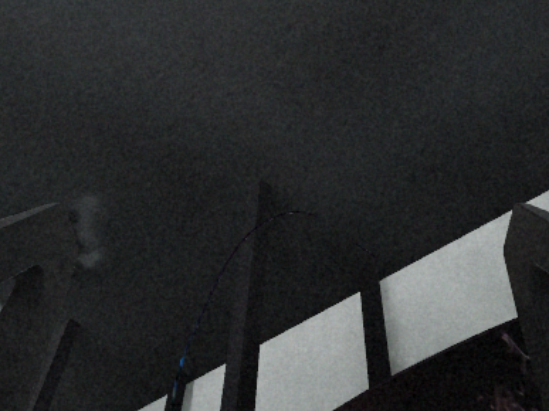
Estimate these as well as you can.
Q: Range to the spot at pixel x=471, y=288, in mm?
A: 1241
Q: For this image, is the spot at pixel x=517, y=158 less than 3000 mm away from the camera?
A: Yes
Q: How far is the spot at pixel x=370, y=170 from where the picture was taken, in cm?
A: 121.4
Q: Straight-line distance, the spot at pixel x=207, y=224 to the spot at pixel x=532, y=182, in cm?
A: 81.3
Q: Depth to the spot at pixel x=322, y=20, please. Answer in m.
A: 0.971
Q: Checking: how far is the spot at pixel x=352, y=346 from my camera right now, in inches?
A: 56.3
